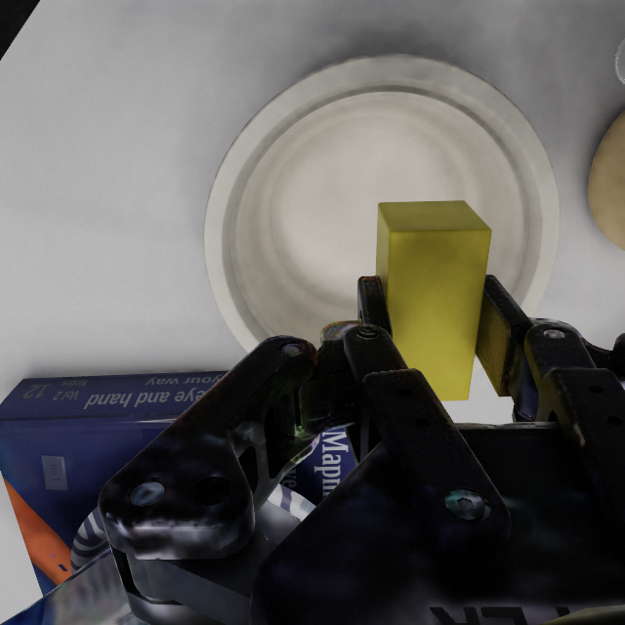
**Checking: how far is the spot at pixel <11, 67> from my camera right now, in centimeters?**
The spot at pixel <11, 67> sits about 25.0 centimetres away.

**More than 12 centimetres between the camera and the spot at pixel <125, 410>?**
Yes

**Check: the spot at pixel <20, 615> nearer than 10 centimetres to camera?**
No

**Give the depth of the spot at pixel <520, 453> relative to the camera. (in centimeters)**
Close to 9.1 centimetres.

